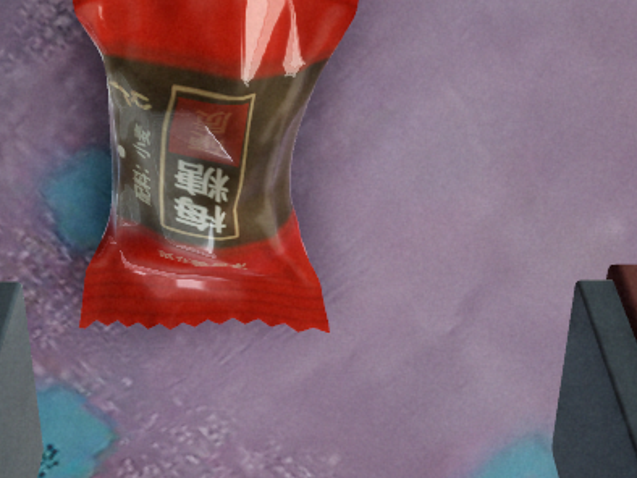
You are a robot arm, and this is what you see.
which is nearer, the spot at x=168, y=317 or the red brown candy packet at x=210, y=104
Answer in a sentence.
The red brown candy packet at x=210, y=104 sits closer.

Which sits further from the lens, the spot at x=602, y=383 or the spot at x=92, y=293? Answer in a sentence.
My answer is the spot at x=92, y=293.

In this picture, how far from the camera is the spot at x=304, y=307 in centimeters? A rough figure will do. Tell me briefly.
Around 20 cm.

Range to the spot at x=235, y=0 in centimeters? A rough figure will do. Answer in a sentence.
It's 17 cm away.

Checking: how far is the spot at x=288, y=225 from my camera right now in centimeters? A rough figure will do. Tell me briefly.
19 cm, roughly.

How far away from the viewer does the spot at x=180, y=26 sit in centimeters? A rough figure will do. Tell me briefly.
17 cm from the camera.

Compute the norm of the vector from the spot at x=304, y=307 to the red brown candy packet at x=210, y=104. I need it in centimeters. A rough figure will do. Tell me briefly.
About 4 cm, straight-line.

